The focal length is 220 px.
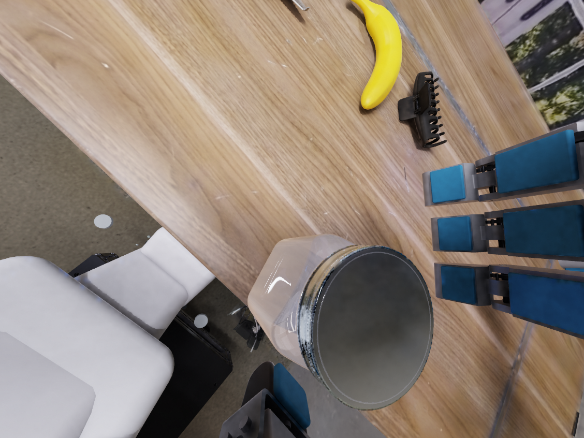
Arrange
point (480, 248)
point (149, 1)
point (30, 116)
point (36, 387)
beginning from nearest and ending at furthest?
point (480, 248) < point (149, 1) < point (36, 387) < point (30, 116)

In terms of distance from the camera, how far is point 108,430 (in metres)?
0.266

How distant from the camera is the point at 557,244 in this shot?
9.5 centimetres

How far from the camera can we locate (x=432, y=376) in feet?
0.948

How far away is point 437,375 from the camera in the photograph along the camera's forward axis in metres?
0.292

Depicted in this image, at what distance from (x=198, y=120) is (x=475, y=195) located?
24.4 cm

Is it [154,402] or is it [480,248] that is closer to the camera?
[480,248]

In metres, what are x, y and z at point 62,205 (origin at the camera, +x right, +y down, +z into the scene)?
(-0.889, -0.049, 0.852)

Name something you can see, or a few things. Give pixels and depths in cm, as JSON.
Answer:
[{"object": "banana", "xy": [391, 41], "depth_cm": 30.2}]

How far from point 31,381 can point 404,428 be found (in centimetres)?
44.4

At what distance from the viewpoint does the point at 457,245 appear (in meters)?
0.139

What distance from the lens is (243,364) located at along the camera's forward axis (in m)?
1.003

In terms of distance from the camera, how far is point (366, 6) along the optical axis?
0.308 metres

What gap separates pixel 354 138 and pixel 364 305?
24.1 centimetres

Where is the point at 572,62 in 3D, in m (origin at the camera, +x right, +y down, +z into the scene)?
(0.567, -0.315, 0.435)

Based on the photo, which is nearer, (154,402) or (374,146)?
(374,146)

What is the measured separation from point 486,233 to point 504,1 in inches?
24.51

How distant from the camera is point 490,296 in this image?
0.441ft
